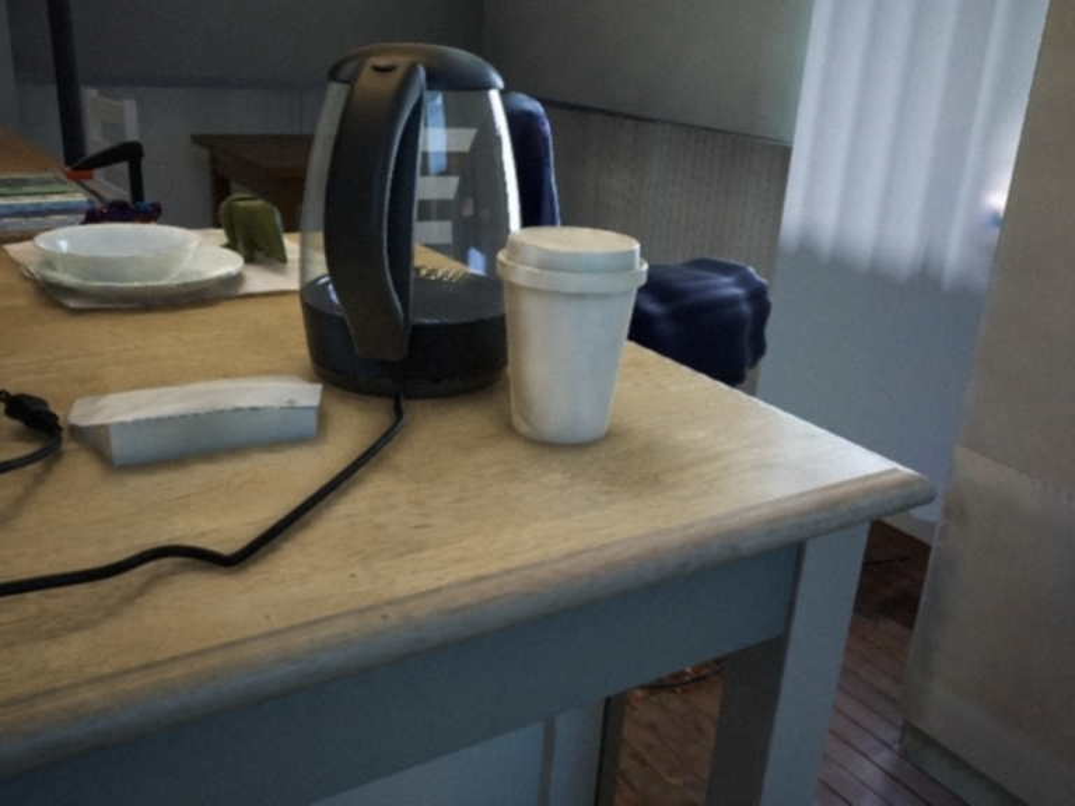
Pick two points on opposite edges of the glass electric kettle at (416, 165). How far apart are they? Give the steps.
Real size ≈ 21.2 cm
Endpoints: (395, 381), (429, 45)
Size in the image = sqrt((429 - 395)^2 + (381 - 45)^2) = 338 px
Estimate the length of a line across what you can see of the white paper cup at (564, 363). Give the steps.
Real size ≈ 6.8 cm
Endpoints: (508, 359), (619, 367)
Size in the image = sqrt((619 - 508)^2 + (367 - 359)^2) = 111 px
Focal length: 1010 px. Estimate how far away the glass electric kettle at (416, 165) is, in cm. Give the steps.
Depth = focal length * real size / size in the image = 1010 * 21.2 / 338 = 63.3 cm
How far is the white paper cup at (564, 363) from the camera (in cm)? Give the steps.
Depth = focal length * real size / size in the image = 1010 * 6.8 / 111 = 61.9 cm
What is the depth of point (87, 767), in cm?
41.0
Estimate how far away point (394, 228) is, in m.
0.616
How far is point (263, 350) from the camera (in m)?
0.754
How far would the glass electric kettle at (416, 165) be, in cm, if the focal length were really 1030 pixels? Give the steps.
Depth = focal length * real size / size in the image = 1030 * 21.2 / 338 = 64.6 cm
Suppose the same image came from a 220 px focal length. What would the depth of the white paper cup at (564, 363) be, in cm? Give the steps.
Depth = focal length * real size / size in the image = 220 * 6.8 / 111 = 13.5 cm
